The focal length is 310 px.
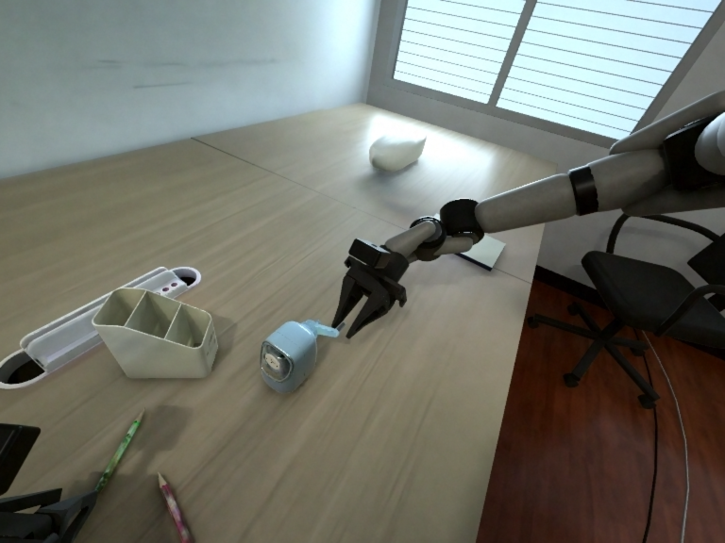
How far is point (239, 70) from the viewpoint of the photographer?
3.859 feet

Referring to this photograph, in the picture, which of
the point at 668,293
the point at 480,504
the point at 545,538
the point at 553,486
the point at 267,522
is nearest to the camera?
the point at 267,522

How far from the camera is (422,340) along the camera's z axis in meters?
0.564

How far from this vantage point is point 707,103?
0.311m

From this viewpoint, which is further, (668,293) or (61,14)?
(668,293)

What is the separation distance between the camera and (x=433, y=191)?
3.537 ft

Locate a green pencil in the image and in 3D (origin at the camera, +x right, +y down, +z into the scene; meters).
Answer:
(114, 459), at (-0.286, 0.218, 0.353)

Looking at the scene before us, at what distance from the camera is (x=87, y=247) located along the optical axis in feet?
2.011

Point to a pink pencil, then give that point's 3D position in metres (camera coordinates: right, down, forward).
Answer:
(172, 509), at (-0.204, 0.256, 0.328)

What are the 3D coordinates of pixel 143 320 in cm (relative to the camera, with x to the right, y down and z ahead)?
(-28.9, 6.6, 40.5)

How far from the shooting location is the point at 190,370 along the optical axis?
43.2 cm

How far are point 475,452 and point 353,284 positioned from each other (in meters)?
0.291

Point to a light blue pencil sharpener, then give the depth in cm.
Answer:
(280, 370), 40.8 cm

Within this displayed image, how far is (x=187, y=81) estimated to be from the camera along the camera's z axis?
3.384ft

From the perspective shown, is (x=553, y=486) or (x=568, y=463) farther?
(x=568, y=463)

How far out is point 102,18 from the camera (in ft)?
2.583

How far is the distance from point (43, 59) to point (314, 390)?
3.315 ft

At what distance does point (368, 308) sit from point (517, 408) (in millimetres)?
1243

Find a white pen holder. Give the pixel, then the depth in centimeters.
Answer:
[137,340], 37.9 centimeters

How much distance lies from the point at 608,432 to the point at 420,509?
1.421 meters

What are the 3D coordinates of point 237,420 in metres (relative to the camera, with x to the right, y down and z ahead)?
(-0.168, 0.201, 0.412)
